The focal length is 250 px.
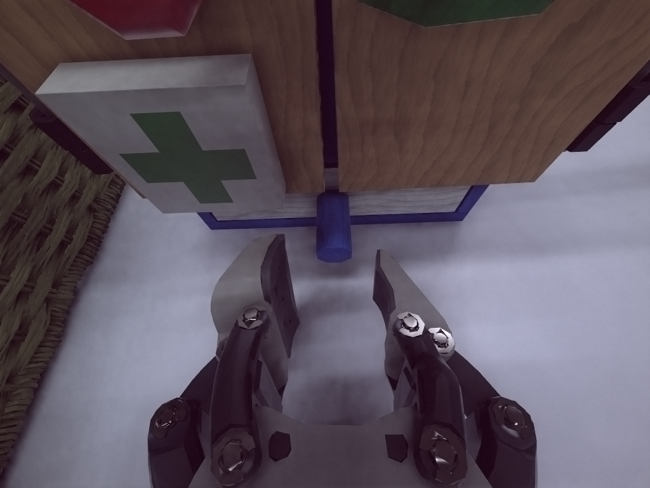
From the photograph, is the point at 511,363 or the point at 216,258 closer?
the point at 511,363

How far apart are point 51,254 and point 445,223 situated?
23.4 cm

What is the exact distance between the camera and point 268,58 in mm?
66

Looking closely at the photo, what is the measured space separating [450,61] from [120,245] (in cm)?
20.8

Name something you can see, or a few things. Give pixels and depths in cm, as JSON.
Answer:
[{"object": "white rectangular slab", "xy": [203, 108], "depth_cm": 6.3}]

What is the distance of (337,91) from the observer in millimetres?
73

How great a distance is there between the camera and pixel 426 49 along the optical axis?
0.064 meters

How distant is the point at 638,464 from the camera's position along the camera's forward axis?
0.349 feet

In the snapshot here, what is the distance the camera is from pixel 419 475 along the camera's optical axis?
0.052 metres

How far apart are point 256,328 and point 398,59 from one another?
83mm

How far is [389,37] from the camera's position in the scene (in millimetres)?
62

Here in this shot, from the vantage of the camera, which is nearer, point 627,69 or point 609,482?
point 627,69

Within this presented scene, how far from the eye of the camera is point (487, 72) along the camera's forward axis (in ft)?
0.226

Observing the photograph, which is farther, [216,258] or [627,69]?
[216,258]

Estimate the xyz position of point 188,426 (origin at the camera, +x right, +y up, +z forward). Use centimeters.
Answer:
(-3.6, -4.8, 6.7)

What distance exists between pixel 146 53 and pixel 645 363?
0.775 ft

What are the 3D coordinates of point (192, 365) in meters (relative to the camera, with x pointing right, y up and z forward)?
(-0.070, -0.064, 0.134)

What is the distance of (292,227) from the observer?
6.77 inches
